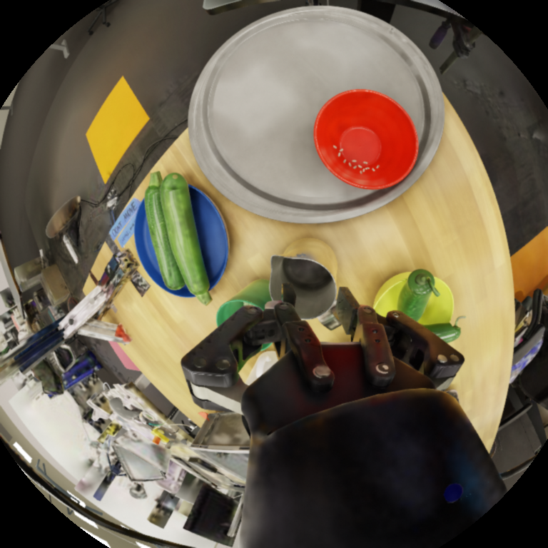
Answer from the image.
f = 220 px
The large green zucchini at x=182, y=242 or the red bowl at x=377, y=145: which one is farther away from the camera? the large green zucchini
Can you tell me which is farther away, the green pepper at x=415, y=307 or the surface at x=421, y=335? the green pepper at x=415, y=307
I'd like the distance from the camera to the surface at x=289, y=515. ~2.3 cm
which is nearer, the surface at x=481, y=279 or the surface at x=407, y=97 the surface at x=407, y=97
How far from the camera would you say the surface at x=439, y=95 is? ~15.5 cm
